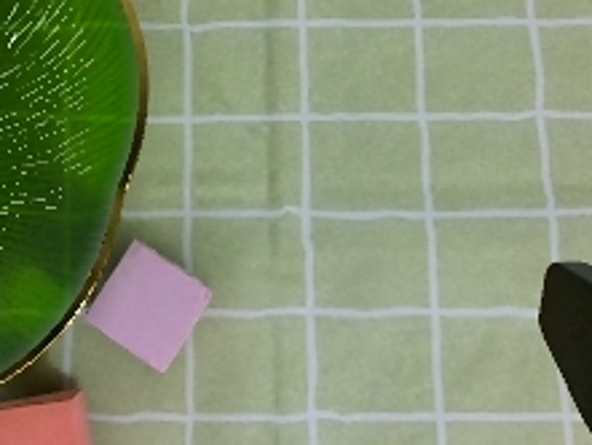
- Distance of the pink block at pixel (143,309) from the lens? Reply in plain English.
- 27.2 cm, roughly.
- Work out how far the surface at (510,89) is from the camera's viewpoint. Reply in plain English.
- The camera is 33.5 cm from the surface at (510,89).
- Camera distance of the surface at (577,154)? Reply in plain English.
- Depth: 33.6 cm.
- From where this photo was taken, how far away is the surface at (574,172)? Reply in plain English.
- Depth: 33.5 cm.
